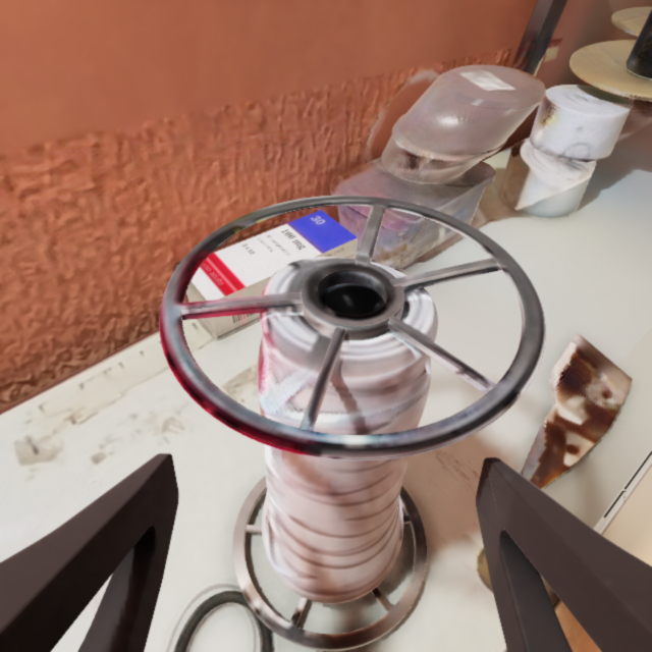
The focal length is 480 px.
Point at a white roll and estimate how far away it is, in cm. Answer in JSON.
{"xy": [538, 175], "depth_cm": 37.9}
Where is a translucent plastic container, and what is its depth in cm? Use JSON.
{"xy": [462, 104], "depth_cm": 28.5}
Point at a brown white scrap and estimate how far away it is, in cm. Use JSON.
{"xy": [574, 382], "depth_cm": 27.1}
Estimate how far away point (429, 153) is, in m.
0.316
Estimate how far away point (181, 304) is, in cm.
11.4
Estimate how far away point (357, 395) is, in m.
0.110
